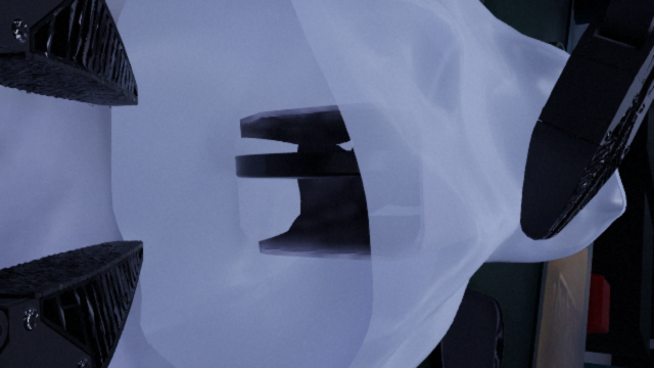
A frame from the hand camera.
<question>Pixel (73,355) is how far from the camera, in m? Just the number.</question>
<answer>0.143</answer>
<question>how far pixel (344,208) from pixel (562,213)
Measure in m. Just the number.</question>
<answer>0.152</answer>
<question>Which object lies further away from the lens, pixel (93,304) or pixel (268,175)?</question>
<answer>pixel (268,175)</answer>
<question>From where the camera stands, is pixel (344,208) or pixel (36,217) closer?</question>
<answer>pixel (36,217)</answer>
